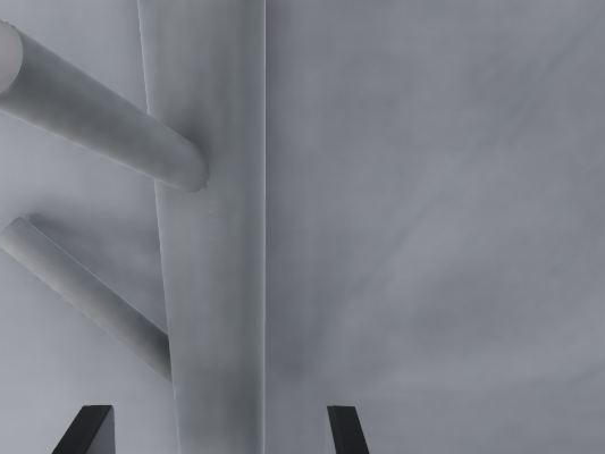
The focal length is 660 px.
Next: depth of the spot at x=3, y=165 minus depth of the peg stand @ x=9, y=73.
8.0 centimeters.
What's the depth to the spot at x=65, y=267?
14.0 centimeters.
What's the distance to the spot at x=454, y=69 from the camera position?
13.3 centimeters.
Between the peg stand @ x=9, y=73 and the spot at x=454, y=69, how far is it?
9.5 centimeters.
The spot at x=416, y=179 is how far from the camera?
14.7 centimeters.
Tell me which of the spot at x=548, y=352 and the spot at x=127, y=185 sits nearer to the lens.
The spot at x=127, y=185.
Is the spot at x=570, y=126 less than 8 centimeters out from the lens? Reply YES or NO.
NO.
Estimate the true distance between the spot at x=416, y=179 and the spot at x=570, y=126.
3.4 centimeters.
